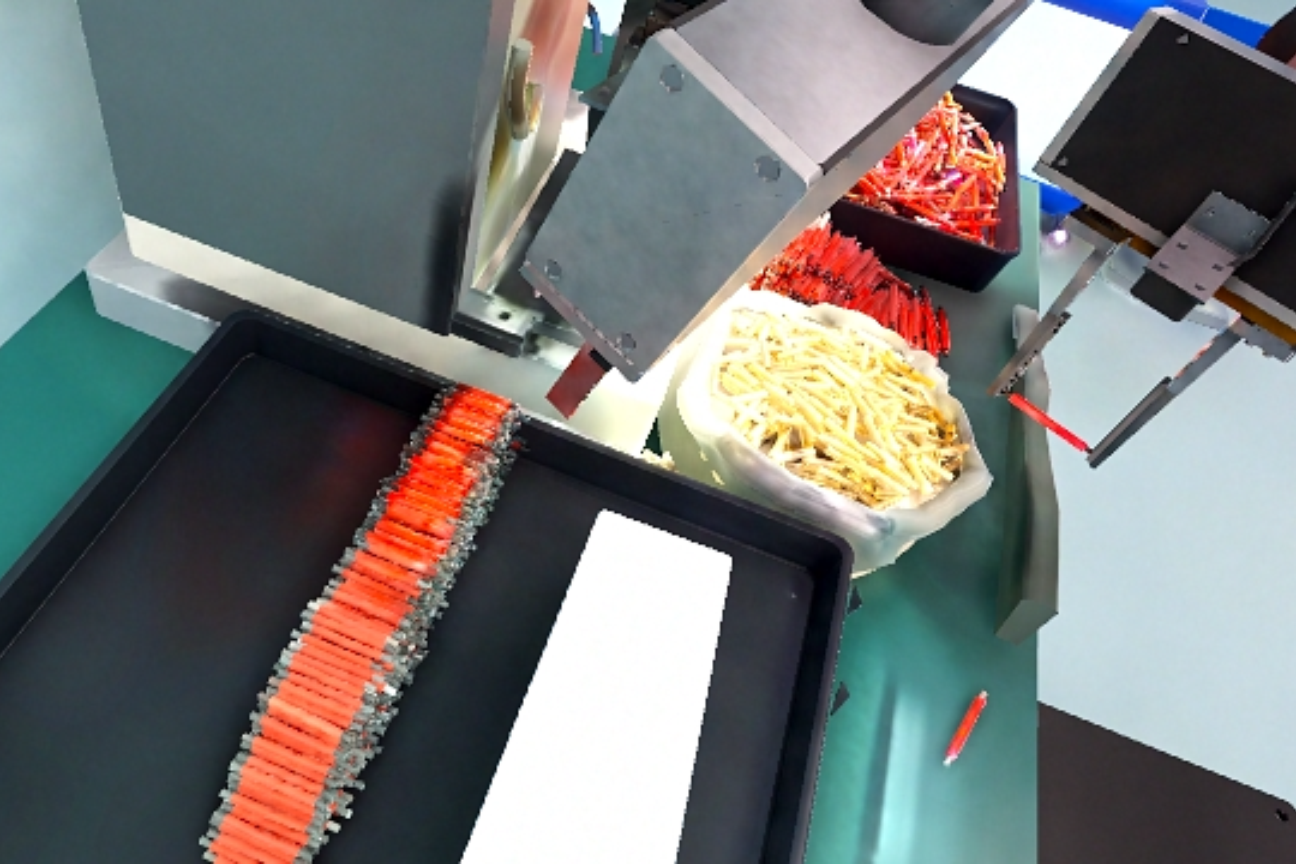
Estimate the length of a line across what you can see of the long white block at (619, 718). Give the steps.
Real span ≈ 6.7 cm
Edge pixels: (530, 684), (695, 748)
Apparent span = √((695 - 530)² + (748 - 684)²) = 177 px
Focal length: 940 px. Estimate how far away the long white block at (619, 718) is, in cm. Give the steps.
Depth = focal length · real span / apparent span = 940 · 6.7 / 177 = 35.6 cm
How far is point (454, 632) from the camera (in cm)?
43.1
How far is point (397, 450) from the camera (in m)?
0.489
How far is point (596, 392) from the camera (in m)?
0.493
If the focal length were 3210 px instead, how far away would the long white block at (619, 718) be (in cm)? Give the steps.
Depth = focal length · real span / apparent span = 3210 · 6.7 / 177 = 121.5 cm
